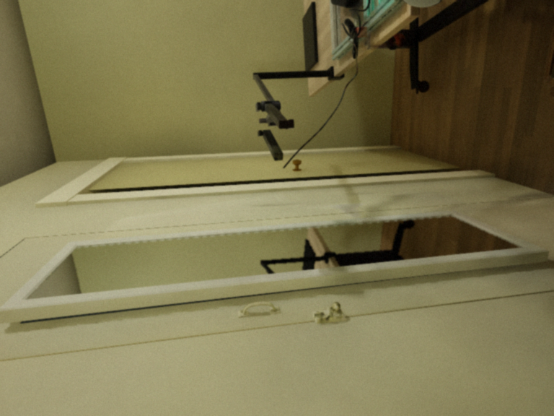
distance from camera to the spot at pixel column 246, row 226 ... 118.9 cm
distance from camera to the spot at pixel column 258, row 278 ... 76.8 cm
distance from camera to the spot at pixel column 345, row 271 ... 79.0 cm
